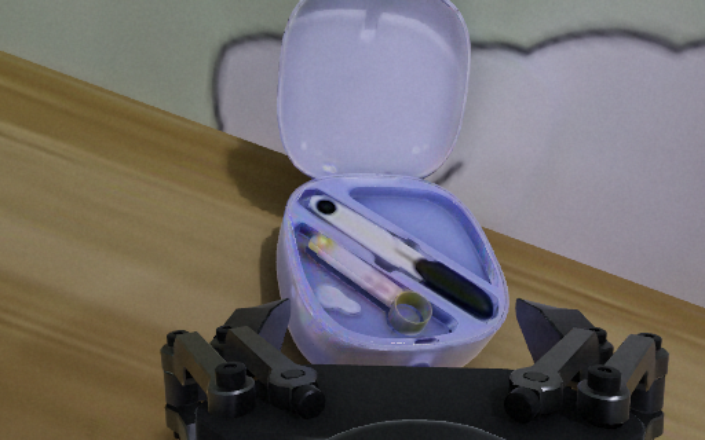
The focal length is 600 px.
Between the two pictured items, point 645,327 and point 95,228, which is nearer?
point 95,228

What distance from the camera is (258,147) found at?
41.4 centimetres

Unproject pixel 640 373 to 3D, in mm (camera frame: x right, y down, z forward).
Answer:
(66, 35, 138)

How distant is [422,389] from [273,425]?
0.117 ft

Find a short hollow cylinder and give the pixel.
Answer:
(402, 327)

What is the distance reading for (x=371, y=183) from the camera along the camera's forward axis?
0.355 meters

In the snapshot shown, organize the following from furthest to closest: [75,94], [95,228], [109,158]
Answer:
[75,94], [109,158], [95,228]

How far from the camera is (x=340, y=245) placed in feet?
1.031

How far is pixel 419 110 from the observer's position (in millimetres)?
372

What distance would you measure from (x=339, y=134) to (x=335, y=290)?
10.4 centimetres

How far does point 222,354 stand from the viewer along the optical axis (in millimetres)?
165

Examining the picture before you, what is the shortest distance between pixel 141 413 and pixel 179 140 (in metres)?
0.189

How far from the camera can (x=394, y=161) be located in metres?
0.376

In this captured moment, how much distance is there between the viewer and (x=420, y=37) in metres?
0.358

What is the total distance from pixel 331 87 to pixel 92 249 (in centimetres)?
16.1

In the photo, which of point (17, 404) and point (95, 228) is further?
point (95, 228)

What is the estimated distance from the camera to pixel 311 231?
322mm

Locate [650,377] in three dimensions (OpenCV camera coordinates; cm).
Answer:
(7.4, 3.9, 14.9)
